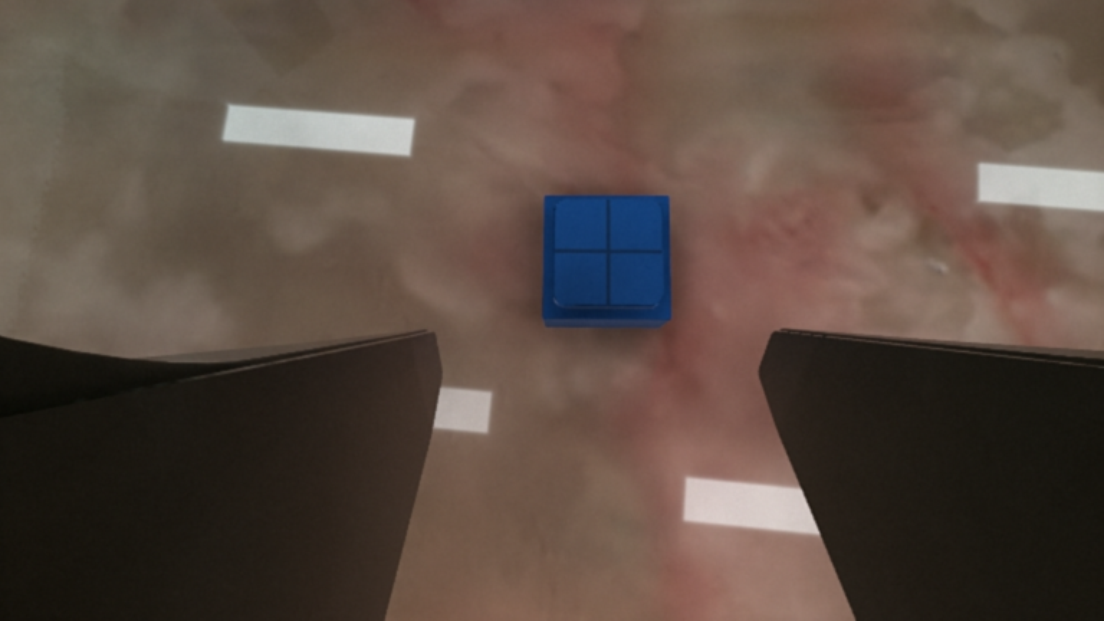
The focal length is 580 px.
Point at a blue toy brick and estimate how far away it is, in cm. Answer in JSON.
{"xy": [587, 240], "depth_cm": 14.1}
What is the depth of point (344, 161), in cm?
17.1
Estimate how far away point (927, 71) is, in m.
0.170
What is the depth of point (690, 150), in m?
0.169
